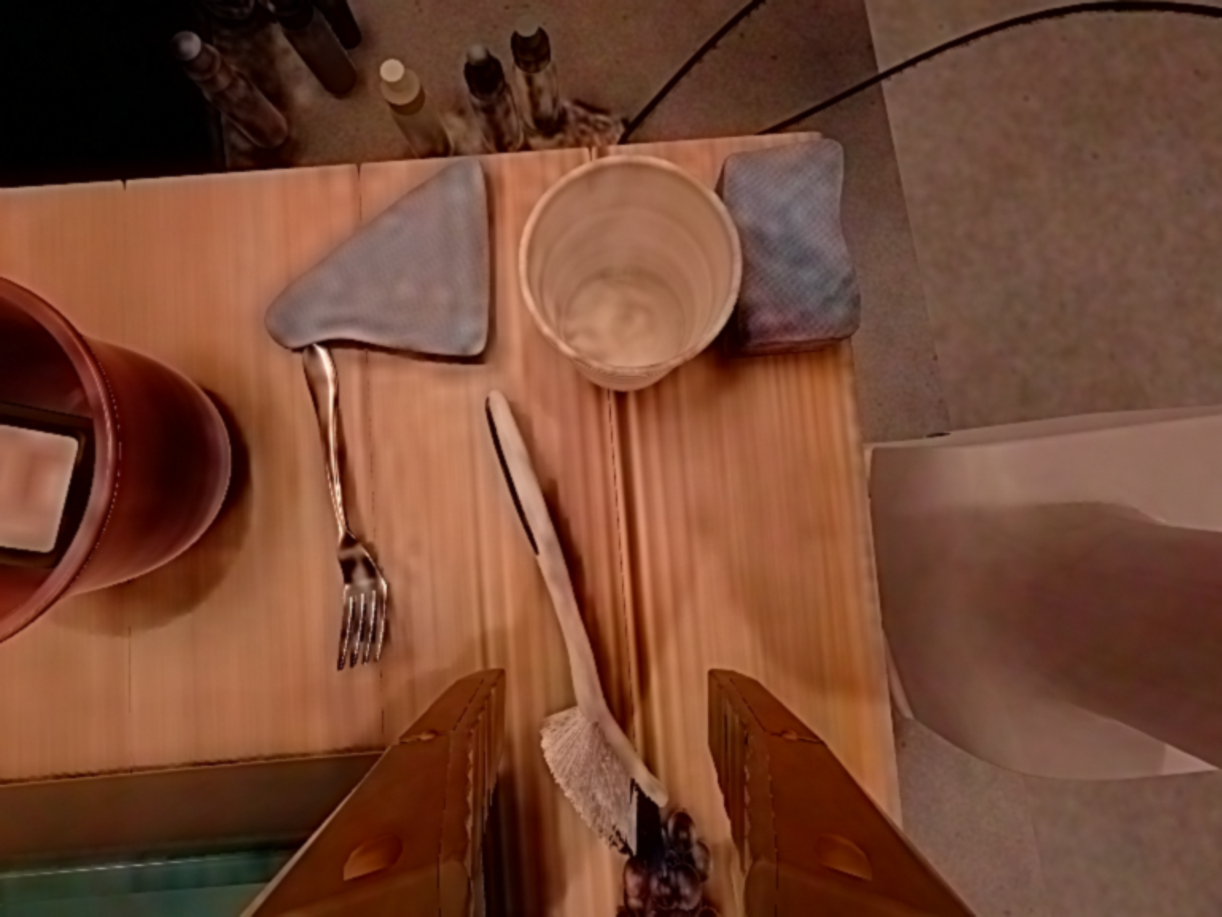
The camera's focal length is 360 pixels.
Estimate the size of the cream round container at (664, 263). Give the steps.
Physical size: about 9.5 cm
Edge pixels: (551, 343), (708, 186)
Apparent size = sqrt((708 - 551)^2 + (343 - 186)^2) = 222 px
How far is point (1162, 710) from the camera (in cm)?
25.8
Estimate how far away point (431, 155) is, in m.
0.663
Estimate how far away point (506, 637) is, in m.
0.218
